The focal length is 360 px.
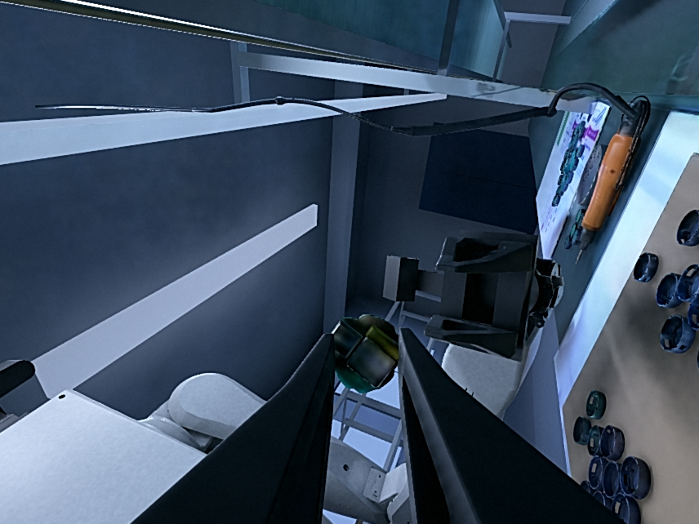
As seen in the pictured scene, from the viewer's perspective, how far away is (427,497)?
3.34 inches

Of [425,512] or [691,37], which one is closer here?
[425,512]

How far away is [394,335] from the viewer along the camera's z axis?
0.12 meters

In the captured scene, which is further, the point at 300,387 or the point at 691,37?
the point at 691,37

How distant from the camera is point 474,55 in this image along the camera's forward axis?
164.0 cm

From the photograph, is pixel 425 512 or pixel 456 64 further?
pixel 456 64

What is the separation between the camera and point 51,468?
45.3 centimetres

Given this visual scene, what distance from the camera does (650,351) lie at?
0.30 m

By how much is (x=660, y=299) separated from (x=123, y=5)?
44.4 cm

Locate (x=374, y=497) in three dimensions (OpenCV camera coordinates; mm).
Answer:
(46, 400, 593)

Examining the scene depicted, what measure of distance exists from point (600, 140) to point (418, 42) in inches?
17.77

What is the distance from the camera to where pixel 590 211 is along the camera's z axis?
536 mm

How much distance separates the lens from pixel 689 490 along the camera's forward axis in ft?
0.69

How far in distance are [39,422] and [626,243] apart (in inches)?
31.62

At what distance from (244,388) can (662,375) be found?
63.6 cm

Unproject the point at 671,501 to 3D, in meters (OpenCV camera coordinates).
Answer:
(0.222, 0.165, 0.224)

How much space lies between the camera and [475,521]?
43 mm
